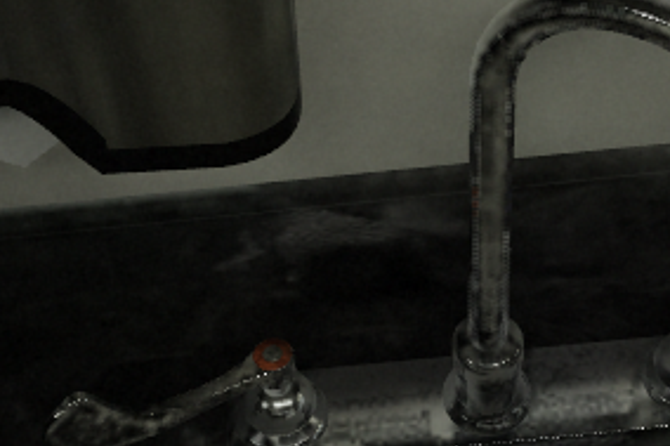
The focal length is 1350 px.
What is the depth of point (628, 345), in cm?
68.8
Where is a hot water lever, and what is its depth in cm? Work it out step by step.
Pixel: (81, 416)
Edge pixels: (42, 437), (294, 367)
Size in pixels = sqrt((294 - 42)**2 + (437 - 367)**2) = 262 px
Actual size ~ 11.6 cm
Distance = focal length * actual size / size in pixels = 1350 * 11.6 / 262 = 59.8 cm
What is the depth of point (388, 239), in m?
0.662
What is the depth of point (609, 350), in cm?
68.6
